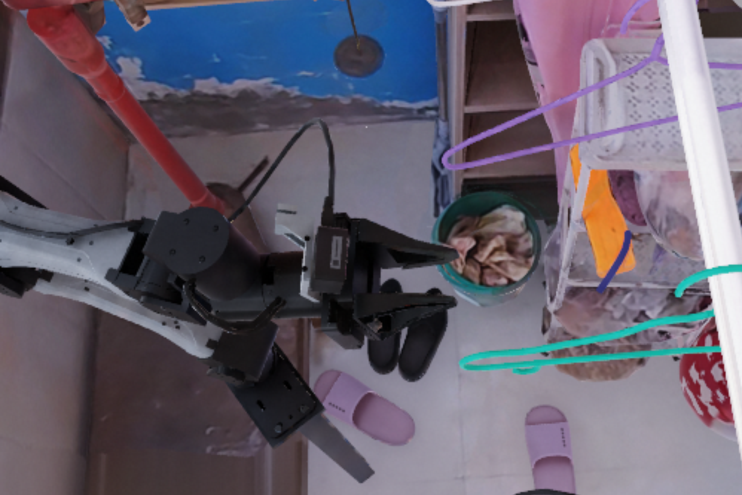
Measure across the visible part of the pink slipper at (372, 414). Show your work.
True size ≈ 27.3 cm
Edges: (315, 381), (413, 437)
Size in the image = √((413 − 315)² + (437 − 381)²) = 113 px
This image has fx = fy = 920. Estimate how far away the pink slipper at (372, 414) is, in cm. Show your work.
Distance = focal length × true size ÷ size in the image = 920 × 27.3 ÷ 113 = 222.3 cm
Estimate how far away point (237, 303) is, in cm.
76.4
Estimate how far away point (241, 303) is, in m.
0.76
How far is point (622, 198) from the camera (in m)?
1.51
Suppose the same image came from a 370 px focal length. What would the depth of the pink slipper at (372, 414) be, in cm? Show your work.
Distance = focal length × true size ÷ size in the image = 370 × 27.3 ÷ 113 = 89.4 cm
